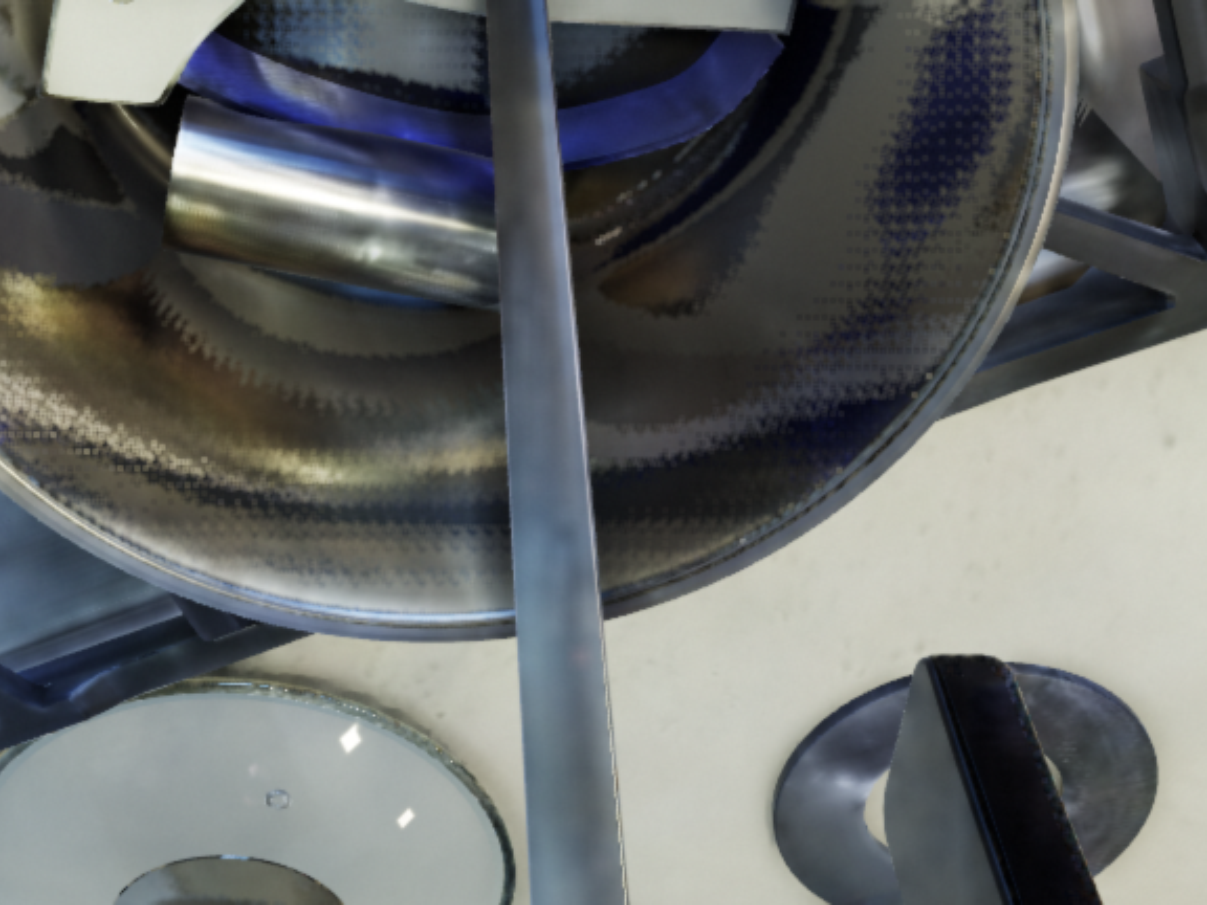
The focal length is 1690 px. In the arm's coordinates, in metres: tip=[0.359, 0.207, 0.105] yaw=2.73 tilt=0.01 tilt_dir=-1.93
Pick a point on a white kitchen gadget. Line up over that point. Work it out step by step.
White kitchen gadget: at (82, 36)
Spot straight below the gripper: above the image
Offset right in the image ≈ -0.060 m
Offset up in the image ≈ -0.017 m
Image right, in the arm's axes = (cos(yaw), sin(yaw)) = (cos(2.73), sin(2.73)) = (-0.916, 0.400)
Image up, in the arm's axes = (-sin(yaw), cos(yaw)) = (-0.400, -0.916)
Move = offset right × image right + offset up × image up = -0.060 × (-0.916, 0.400) + (-0.017) × (-0.400, -0.916) = (0.062, -0.008) m
New position = tip + move = (0.359, 0.207) + (0.062, -0.008) = (0.421, 0.199) m
Length of the move = √(0.062² + (-0.008)²) = 0.063 m
Already lined up (within 0.02 m)? 0.063 ≥ 0.02, so no
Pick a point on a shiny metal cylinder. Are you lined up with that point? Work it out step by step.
Shiny metal cylinder: at (376, 235)
Spot straight below the gripper: above the image
Offset right in the image ≈ -0.007 m
Offset up in the image ≈ -0.051 m
Image right, in the arm's axes = (cos(yaw), sin(yaw)) = (cos(2.73), sin(2.73)) = (-0.916, 0.400)
Image up, in the arm's axes = (-sin(yaw), cos(yaw)) = (-0.400, -0.916)
Move = offset right × image right + offset up × image up = -0.007 × (-0.916, 0.400) + (-0.051) × (-0.400, -0.916) = (0.027, 0.044) m
New position = tip + move = (0.359, 0.207) + (0.027, 0.044) = (0.386, 0.251) m
Length of the move = √(0.027² + 0.044²) = 0.052 m
Lined up (within 0.02 m)? 0.052 ≥ 0.02, so no
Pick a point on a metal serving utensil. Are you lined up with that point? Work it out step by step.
Metal serving utensil: at (554, 788)
Spot straight below the gripper: above the image
Offset right in the image ≈ 0.023 m
Offset up in the image ≈ -0.100 m
Image right, in the arm's axes = (cos(yaw), sin(yaw)) = (cos(2.73), sin(2.73)) = (-0.916, 0.400)
Image up, in the arm's axes = (-sin(yaw), cos(yaw)) = (-0.400, -0.916)
Move = offset right × image right + offset up × image up = 0.023 × (-0.916, 0.400) + (-0.100) × (-0.400, -0.916) = (0.019, 0.101) m
New position = tip + move = (0.359, 0.207) + (0.019, 0.101) = (0.378, 0.308) m
Length of the move = √(0.019² + 0.101²) = 0.103 m
Lined up (within 0.02 m)? 0.103 ≥ 0.02, so no
